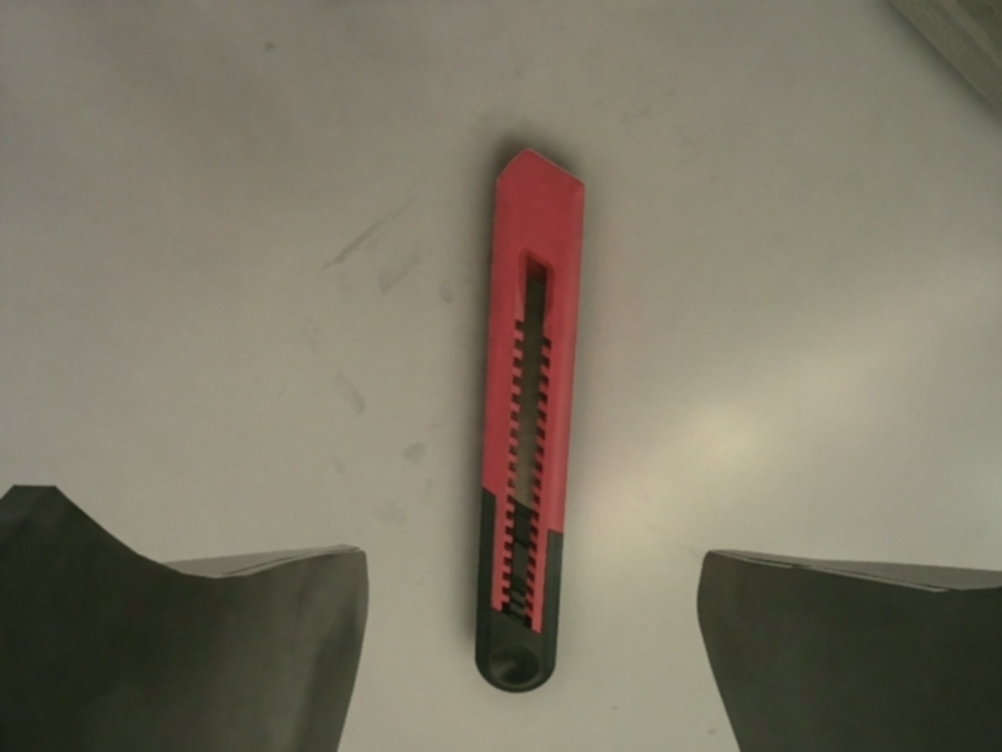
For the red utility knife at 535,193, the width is 2.3 centimeters.
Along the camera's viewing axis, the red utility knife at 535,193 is 16.8 centimeters out.
